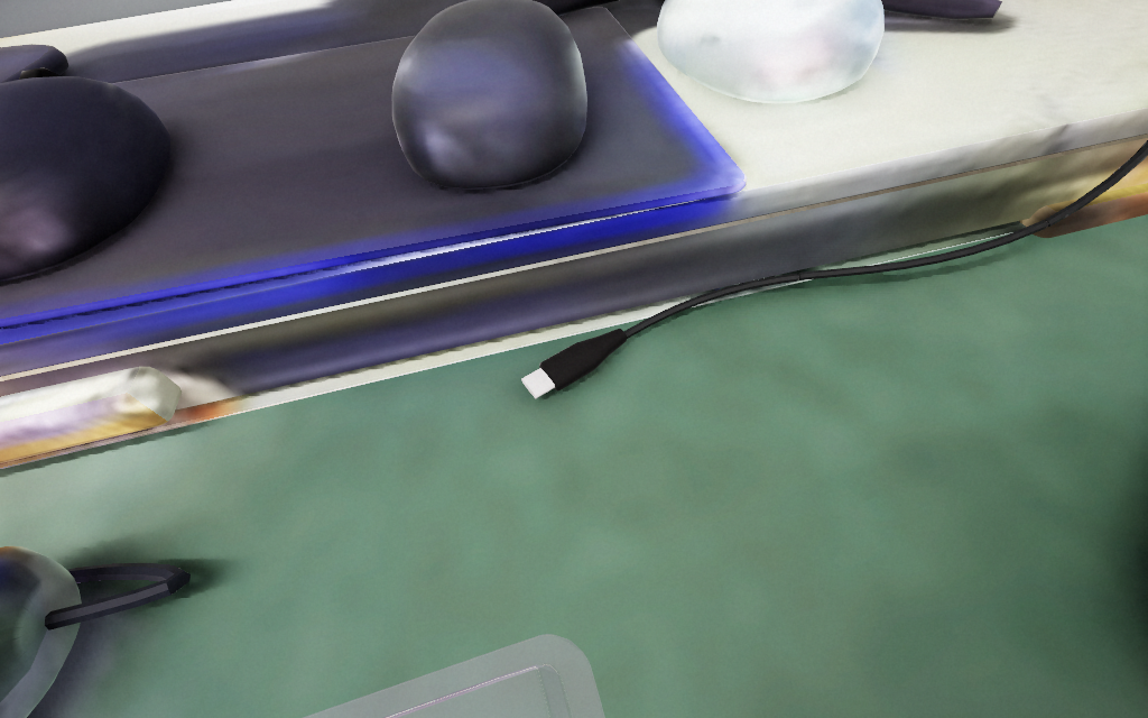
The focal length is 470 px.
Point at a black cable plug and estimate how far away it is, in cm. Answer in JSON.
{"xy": [565, 374], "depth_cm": 13.7}
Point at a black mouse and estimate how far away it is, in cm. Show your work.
Location: (518, 118)
Opposite edges: (392, 94), (587, 94)
Apparent size = 587 − 392 = 195 px
Real size ≈ 5.6 cm
Distance from the camera = focal length × real size / apparent size = 470 × 5.6 / 195 = 13.5 cm
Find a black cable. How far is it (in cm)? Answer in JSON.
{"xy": [662, 315], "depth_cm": 15.2}
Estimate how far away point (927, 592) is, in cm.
10.1
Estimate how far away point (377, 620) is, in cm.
10.7
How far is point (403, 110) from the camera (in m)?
0.128
